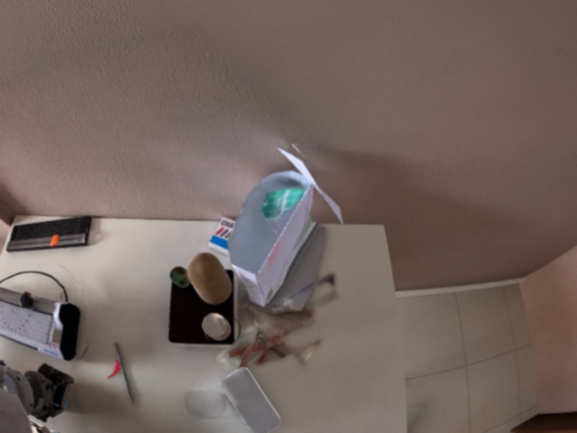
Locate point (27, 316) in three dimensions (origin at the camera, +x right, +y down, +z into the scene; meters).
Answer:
(-0.640, 0.244, 0.442)

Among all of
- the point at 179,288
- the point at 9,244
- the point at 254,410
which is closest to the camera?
the point at 254,410

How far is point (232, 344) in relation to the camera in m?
0.48

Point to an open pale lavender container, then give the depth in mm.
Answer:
[266, 256], 593 mm

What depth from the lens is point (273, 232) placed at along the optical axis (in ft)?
1.95

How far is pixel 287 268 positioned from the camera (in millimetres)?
602

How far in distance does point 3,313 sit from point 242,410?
672 millimetres

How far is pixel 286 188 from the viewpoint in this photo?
558 mm

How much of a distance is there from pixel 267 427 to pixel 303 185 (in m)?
0.47

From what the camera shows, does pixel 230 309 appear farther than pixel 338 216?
No

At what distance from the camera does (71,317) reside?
488 mm

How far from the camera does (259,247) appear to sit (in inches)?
21.37

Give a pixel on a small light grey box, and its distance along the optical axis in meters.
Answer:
[256,412], 0.425 meters

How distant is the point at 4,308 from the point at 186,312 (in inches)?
21.70

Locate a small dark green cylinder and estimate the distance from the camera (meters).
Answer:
(180, 276), 0.499 meters

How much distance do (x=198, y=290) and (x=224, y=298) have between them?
0.07m

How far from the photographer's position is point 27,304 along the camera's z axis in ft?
1.41

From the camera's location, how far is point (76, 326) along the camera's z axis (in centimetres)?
50.0

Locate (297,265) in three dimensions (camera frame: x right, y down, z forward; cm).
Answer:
(2.2, 11.3, 63.9)

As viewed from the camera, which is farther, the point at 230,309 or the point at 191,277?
the point at 230,309

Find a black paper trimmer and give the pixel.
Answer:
[79, 233]
